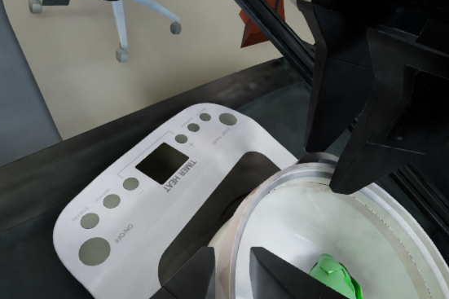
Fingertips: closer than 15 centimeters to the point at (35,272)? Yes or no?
Yes

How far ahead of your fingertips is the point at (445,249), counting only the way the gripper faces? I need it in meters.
Around 0.187 meters to go.

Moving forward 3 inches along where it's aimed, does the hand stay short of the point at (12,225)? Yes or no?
No

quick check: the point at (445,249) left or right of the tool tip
Hmm, right.

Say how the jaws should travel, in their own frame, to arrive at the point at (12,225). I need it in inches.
The TCP reaches the point at (12,225) after a tool-frame translation of 4.3 inches left, 0.4 inches down and 2.3 inches forward.

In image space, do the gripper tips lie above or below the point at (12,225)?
In the camera image, the gripper tips are below the point at (12,225).

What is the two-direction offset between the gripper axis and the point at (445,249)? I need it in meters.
It's 0.232 meters right and 0.093 meters down in the gripper's frame.

